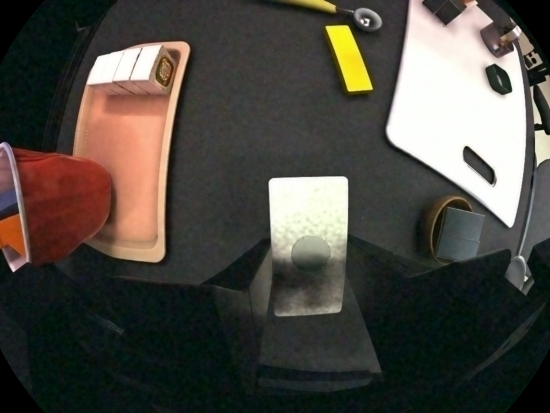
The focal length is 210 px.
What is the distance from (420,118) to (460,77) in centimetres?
10.4

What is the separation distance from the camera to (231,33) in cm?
15.8

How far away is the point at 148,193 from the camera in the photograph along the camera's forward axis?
177mm

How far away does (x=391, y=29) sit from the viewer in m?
0.152

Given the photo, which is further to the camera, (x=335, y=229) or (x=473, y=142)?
(x=473, y=142)

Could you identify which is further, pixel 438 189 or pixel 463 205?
pixel 438 189

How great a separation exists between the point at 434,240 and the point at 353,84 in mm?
169

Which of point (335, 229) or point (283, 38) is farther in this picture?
point (283, 38)

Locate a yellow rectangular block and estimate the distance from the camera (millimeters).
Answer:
[347,58], 150 millimeters

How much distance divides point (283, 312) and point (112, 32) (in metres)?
0.363

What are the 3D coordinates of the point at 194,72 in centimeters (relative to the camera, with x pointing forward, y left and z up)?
(16.4, 7.6, 12.6)

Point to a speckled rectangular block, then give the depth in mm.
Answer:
(300, 228), 95 mm

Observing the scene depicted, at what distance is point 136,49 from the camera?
0.399 ft

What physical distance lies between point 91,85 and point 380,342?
285 mm

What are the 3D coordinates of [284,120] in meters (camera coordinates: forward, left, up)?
(0.169, -0.008, 0.072)

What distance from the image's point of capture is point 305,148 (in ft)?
0.564

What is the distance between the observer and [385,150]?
0.170m

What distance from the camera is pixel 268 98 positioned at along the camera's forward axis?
0.167m

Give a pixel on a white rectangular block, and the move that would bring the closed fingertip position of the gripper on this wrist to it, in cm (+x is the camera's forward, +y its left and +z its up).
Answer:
(127, 64), offset (1.5, 14.2, 14.3)

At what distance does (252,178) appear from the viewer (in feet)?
0.577

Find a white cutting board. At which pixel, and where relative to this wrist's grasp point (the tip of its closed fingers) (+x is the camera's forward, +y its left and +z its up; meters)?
(438, 77), offset (0.043, -0.160, 0.159)
